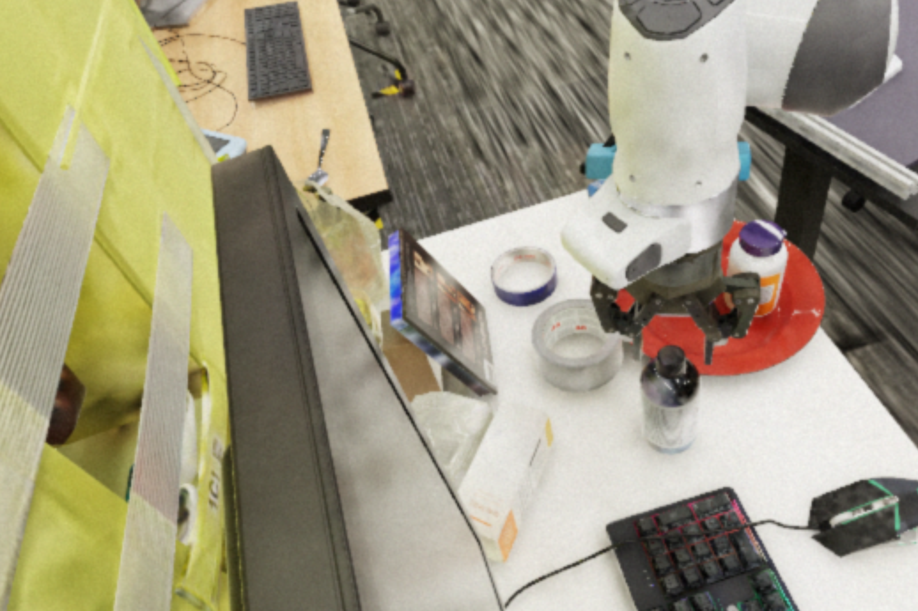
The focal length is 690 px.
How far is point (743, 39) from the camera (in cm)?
39.5
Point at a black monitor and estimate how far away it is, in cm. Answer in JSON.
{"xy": [330, 569], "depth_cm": 15.6}
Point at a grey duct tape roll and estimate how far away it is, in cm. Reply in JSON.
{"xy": [582, 379], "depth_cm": 77.3}
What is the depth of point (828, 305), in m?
1.755
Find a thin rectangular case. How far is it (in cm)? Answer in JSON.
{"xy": [456, 317], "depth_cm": 79.3}
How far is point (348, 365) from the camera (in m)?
0.267
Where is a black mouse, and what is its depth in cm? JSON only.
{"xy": [890, 512], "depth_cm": 62.5}
